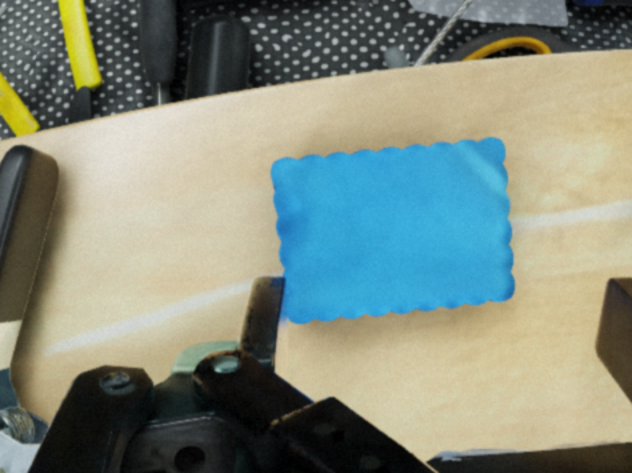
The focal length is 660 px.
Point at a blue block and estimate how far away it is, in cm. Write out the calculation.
Pixel: (450, 199)
Opposite edges: (281, 242), (507, 219)
Span in pixels = sqrt((507 - 281)**2 + (242 - 219)**2) = 227 px
Physical span ~ 6.1 cm
Distance from the camera = focal length * physical span / span in pixels = 660 * 6.1 / 227 = 17.7 cm
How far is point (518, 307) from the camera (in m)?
0.208
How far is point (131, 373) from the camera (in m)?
0.100
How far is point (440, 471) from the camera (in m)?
0.088
